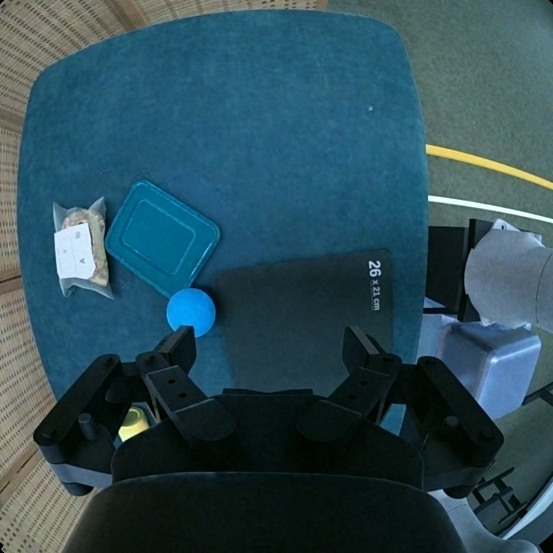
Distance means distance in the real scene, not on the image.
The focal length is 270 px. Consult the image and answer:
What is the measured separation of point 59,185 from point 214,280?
12.30 inches

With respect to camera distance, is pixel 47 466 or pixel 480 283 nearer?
pixel 480 283

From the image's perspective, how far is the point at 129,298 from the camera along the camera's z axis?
353 mm

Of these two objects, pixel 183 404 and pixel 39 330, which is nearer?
pixel 183 404

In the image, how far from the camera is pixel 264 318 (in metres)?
0.361

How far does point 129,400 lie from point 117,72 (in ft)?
1.534

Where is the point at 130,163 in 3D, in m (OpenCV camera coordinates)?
(-0.207, -0.160, 0.318)

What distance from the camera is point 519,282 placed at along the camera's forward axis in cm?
24.9

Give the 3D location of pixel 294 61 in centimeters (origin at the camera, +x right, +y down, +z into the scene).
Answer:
(2.6, -31.0, 29.9)

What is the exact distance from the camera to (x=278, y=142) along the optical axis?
32.2 centimetres

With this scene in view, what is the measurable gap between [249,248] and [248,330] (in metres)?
0.114

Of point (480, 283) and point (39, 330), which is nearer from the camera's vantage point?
point (480, 283)

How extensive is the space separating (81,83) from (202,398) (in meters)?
0.525

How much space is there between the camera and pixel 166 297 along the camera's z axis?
355 millimetres

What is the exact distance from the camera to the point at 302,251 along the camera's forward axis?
13.76 inches

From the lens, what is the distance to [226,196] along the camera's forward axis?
33.3 centimetres

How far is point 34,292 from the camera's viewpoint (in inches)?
13.59
